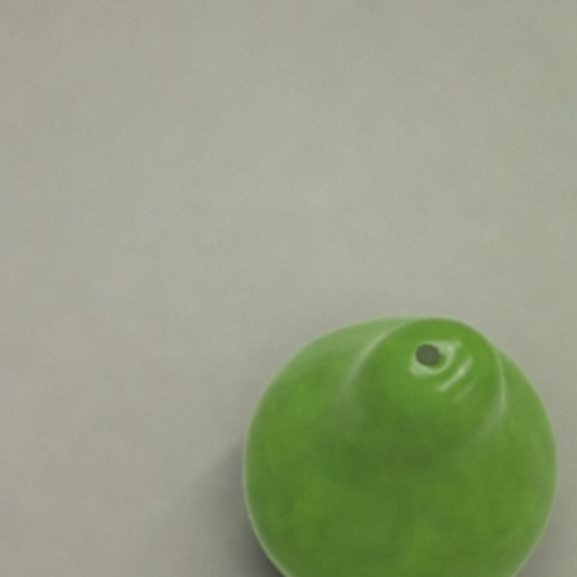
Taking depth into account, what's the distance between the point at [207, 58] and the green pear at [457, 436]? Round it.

8 inches.

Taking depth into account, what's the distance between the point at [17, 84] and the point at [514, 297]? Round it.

6 inches.

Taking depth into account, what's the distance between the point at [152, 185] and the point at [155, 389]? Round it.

3 inches.

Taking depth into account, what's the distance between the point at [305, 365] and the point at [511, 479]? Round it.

2 inches.

